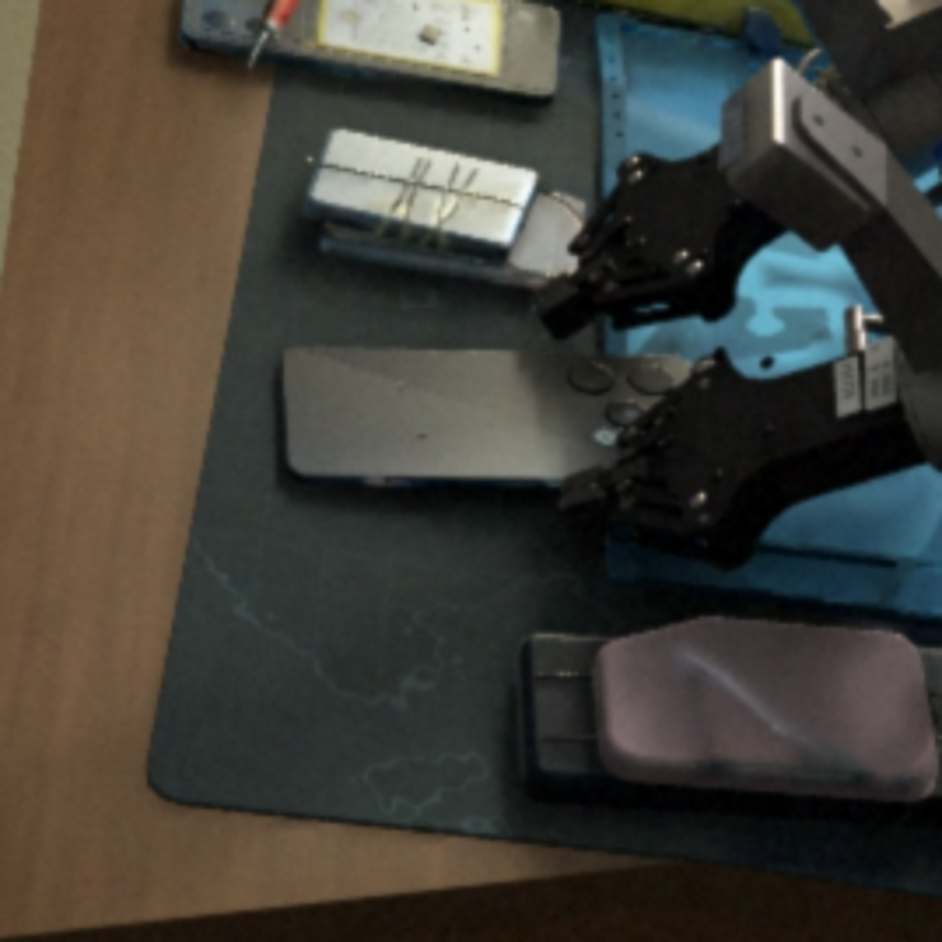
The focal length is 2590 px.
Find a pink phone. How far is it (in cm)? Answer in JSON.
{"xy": [761, 712], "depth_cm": 93.4}
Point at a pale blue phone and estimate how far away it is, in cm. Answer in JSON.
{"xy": [502, 201], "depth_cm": 110.8}
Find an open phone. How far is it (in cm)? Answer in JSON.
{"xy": [348, 8], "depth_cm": 119.8}
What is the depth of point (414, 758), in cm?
91.3
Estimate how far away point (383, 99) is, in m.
1.173
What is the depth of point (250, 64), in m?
1.140
